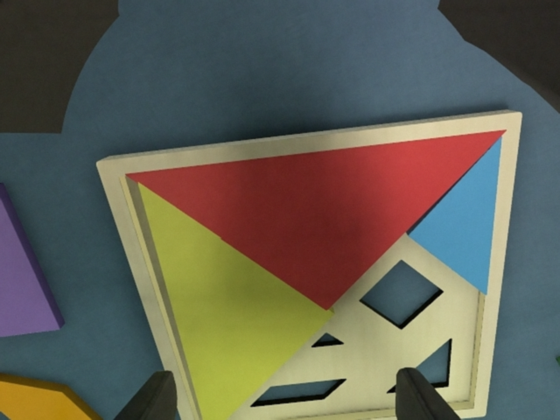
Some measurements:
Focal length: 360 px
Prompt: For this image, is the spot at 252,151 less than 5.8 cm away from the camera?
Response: no

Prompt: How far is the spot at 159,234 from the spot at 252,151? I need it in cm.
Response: 4.3

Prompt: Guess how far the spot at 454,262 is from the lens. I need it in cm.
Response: 12.8

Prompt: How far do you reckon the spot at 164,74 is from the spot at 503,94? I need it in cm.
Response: 10.7

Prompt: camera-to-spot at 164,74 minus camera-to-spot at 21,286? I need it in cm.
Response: -2.2

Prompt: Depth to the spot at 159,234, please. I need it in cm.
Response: 12.1

